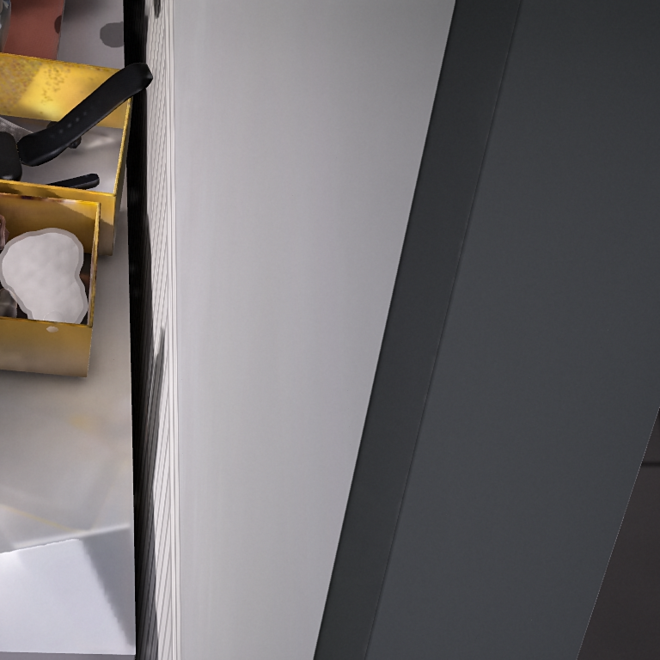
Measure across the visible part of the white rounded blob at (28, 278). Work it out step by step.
Actual span ≈ 4.5 cm
Opposite edges: (0, 281), (78, 274)
Span in pixels = √((78 − 0)² + (281 − 274)²) = 78 px
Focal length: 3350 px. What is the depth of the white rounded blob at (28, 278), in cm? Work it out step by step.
Depth = focal length × actual span ÷ span in pixels = 3350 × 4.5 ÷ 78 = 193.3 cm
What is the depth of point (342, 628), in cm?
112.0
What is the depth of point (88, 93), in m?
2.012
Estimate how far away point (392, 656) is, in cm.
106.1
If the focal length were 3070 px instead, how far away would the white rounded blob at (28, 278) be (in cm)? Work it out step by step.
Depth = focal length × actual span ÷ span in pixels = 3070 × 4.5 ÷ 78 = 177.1 cm
